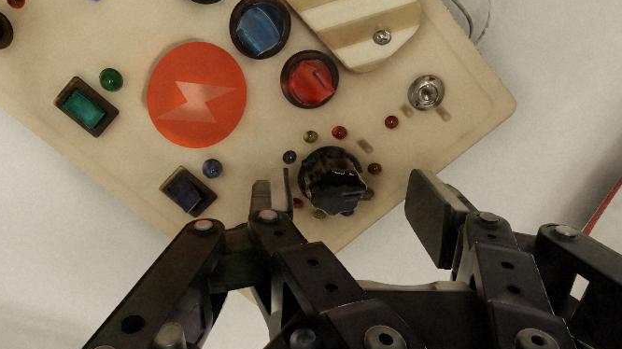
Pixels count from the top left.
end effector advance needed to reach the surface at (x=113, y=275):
0.040 meters
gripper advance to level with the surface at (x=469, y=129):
0.013 meters
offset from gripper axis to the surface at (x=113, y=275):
0.121 meters to the left and 0.077 meters down
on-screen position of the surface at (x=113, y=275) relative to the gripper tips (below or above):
below
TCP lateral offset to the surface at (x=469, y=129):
0.052 meters to the right
